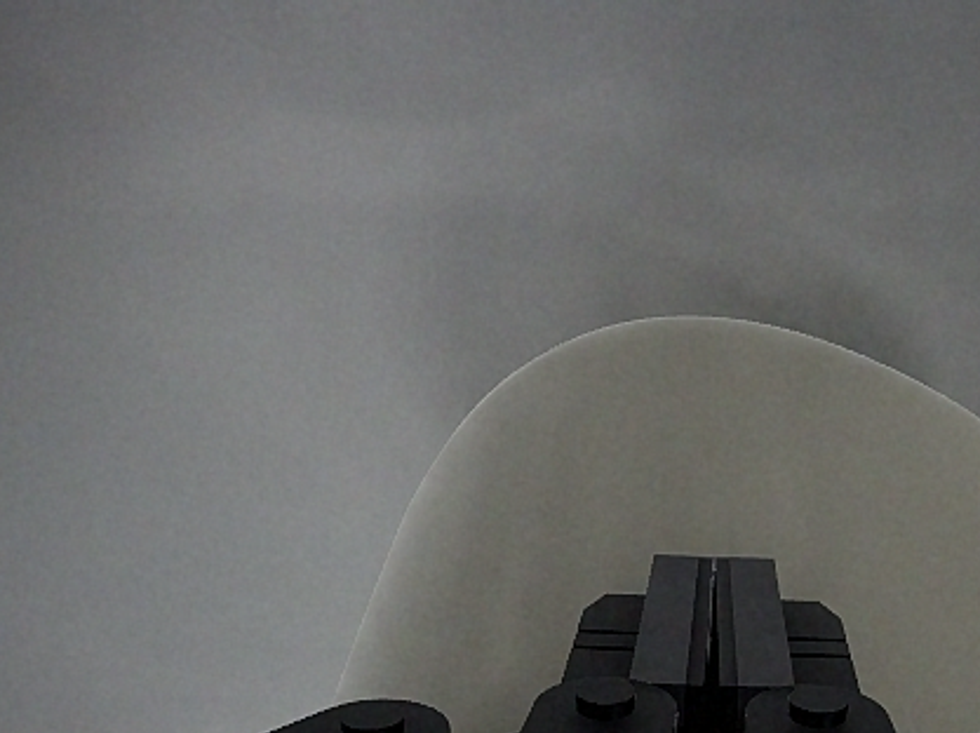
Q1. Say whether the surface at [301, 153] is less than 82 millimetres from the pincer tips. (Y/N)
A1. N.

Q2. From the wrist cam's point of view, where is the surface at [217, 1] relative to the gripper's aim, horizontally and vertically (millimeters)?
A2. 86 millimetres left and 74 millimetres up, then it's aligned.

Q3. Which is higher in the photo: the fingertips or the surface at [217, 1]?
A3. In the photo, the surface at [217, 1] appears higher than the fingertips.

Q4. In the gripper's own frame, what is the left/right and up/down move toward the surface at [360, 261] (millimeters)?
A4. 70 millimetres left and 26 millimetres up to line up with the surface at [360, 261].

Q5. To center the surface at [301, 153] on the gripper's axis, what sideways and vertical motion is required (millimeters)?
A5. The in-plane displacement from the gripper axis to the surface at [301, 153] amounts to 77 millimetres left and 48 millimetres up.

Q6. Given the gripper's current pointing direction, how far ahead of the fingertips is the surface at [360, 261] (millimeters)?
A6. Approx. 130 millimetres.

